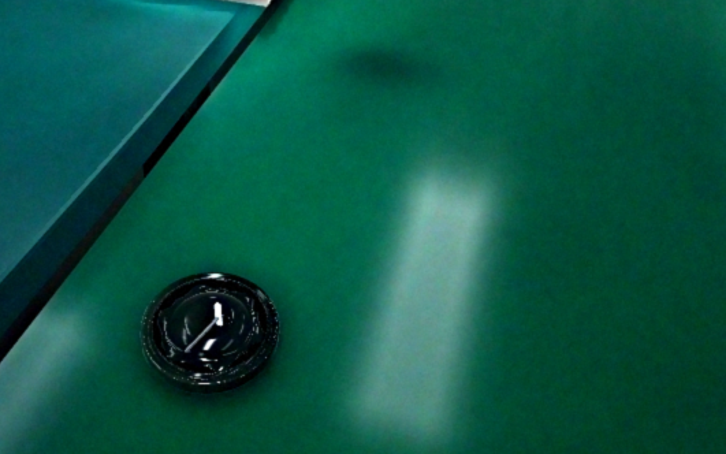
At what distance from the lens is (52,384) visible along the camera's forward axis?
279mm

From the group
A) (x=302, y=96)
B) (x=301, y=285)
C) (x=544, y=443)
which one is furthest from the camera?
(x=302, y=96)

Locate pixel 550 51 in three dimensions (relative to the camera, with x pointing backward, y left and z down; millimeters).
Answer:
(-540, -144, -137)

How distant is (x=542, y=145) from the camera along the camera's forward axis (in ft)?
1.464

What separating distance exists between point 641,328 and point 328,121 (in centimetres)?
21.8

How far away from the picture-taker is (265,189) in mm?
384

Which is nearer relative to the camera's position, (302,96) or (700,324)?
(700,324)

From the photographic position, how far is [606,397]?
31.2cm

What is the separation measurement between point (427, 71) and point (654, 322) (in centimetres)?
23.8

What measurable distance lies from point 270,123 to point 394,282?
147mm

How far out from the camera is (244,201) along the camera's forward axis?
1.229ft

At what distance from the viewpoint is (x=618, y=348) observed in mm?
333

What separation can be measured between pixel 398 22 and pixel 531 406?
34.8cm

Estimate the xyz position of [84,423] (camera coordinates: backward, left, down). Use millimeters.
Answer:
(-269, 113, 79)

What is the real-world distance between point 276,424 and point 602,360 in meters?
0.153

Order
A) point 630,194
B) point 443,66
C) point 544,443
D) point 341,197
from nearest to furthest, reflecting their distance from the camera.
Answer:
point 544,443 → point 341,197 → point 630,194 → point 443,66

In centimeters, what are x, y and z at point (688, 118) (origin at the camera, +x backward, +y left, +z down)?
(-49.0, -22.3, -7.5)

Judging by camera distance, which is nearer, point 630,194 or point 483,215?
point 483,215

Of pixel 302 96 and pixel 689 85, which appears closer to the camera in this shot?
pixel 302 96

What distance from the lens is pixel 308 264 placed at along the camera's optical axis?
0.347 meters

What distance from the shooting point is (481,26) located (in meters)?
0.559

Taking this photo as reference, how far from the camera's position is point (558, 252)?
1.234 feet

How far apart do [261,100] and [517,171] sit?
0.559ft
